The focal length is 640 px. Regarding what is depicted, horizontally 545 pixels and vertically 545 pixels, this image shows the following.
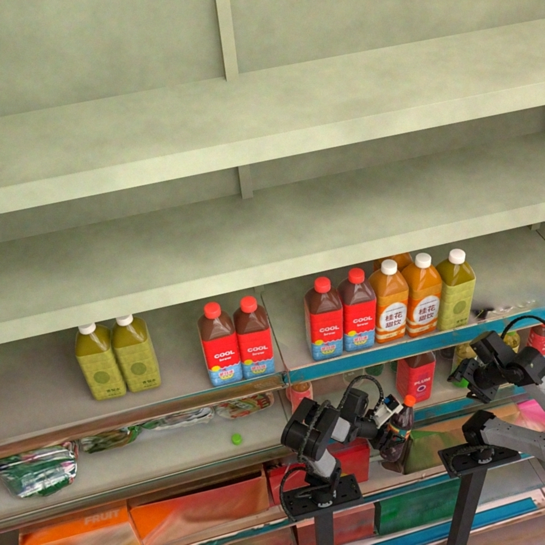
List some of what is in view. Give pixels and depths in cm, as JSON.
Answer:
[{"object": "big olive green bottle", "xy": [453, 308], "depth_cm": 166.7}, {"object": "big red drink bottle", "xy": [254, 334], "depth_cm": 154.8}]

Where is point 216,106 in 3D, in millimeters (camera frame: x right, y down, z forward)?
(-120, -358, 1372)

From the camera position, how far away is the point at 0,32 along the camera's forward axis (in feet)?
4.281

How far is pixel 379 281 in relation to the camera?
1.602 meters

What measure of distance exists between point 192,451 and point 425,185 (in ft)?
3.325

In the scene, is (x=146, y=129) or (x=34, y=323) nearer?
(x=146, y=129)

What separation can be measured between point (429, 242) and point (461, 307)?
24.5 centimetres

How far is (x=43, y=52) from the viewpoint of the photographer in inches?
53.14

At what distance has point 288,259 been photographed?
1.482 m

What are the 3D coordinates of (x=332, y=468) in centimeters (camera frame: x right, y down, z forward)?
(15.3, 49.6, 161.4)

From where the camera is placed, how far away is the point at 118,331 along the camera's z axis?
5.035 feet

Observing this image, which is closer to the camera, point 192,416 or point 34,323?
point 34,323

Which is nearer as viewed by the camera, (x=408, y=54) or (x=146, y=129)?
(x=146, y=129)

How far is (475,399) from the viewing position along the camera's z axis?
1.638m

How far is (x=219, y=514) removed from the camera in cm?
200.1

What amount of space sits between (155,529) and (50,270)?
36.29 inches

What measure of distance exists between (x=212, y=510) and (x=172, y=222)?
0.937m

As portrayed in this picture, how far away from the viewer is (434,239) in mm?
1536
